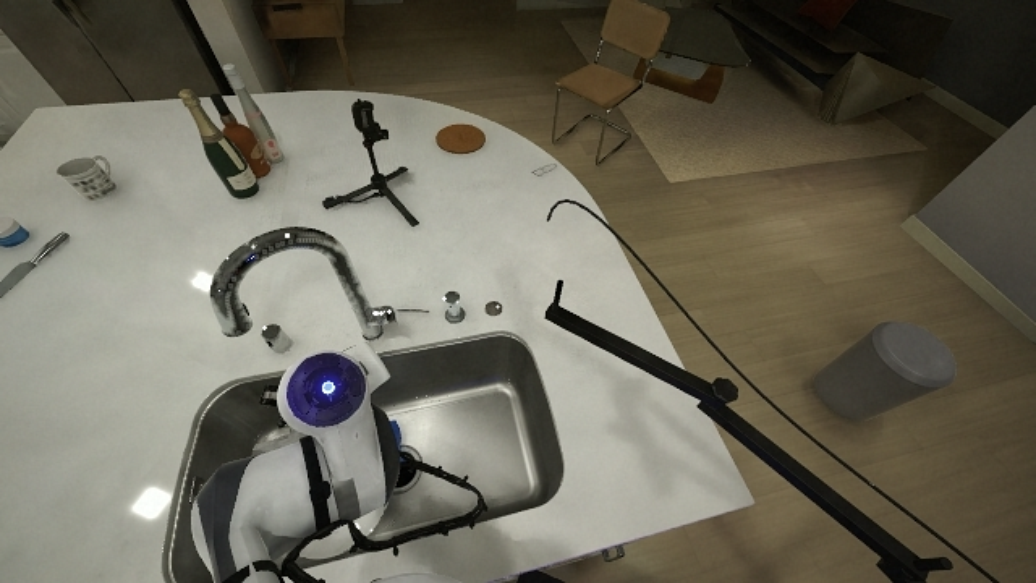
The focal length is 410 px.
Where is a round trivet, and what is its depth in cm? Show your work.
Location: (465, 143)
Edge pixels: (435, 139), (485, 139)
Apparent size = 485 - 435 = 50 px
Physical size: about 18.0 cm
Distance = focal length * physical size / apparent size = 410 * 18.0 / 50 = 147.6 cm
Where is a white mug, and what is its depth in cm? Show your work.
Location: (76, 170)
Edge pixels: (79, 158), (93, 200)
Apparent size = sqrt((93 - 79)^2 + (200 - 158)^2) = 44 px
Physical size: about 13.0 cm
Distance = focal length * physical size / apparent size = 410 * 13.0 / 44 = 121.1 cm
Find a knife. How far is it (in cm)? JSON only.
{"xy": [28, 266], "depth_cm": 108.7}
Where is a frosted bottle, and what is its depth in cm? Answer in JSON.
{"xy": [266, 131], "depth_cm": 130.6}
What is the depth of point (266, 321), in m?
1.020
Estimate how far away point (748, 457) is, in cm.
178.4
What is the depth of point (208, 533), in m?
0.338
